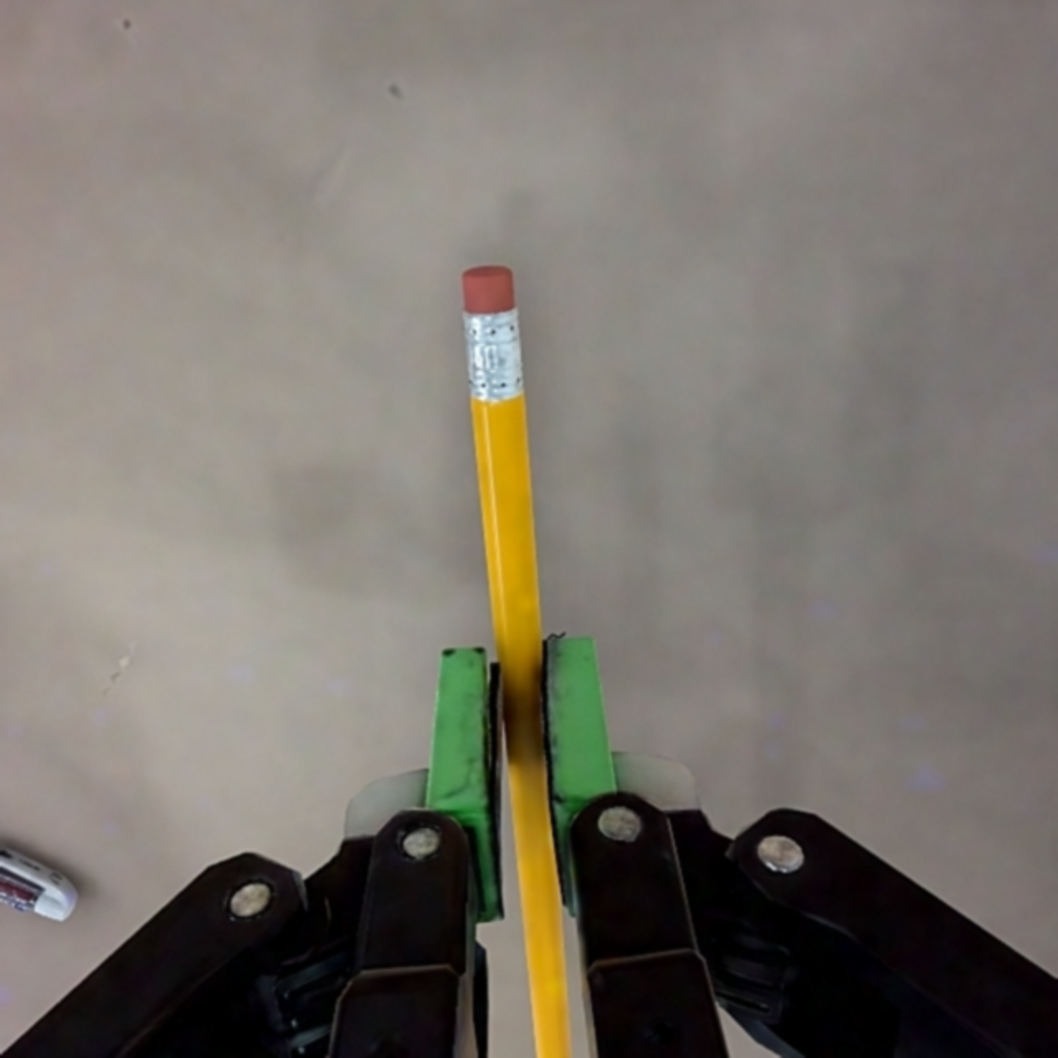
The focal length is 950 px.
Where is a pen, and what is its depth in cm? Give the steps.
Pixel: (37, 878)
Edge pixels: (20, 910), (42, 865)
Span in the image = sqrt((42 - 20)^2 + (910 - 865)^2) = 50 px
Actual span: about 1.5 cm
Distance from the camera = focal length * actual span / span in the image = 950 * 1.5 / 50 = 28.5 cm
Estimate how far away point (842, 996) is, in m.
0.115
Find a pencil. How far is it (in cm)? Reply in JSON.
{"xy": [539, 906], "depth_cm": 17.3}
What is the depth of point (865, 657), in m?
0.193
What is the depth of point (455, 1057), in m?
0.086
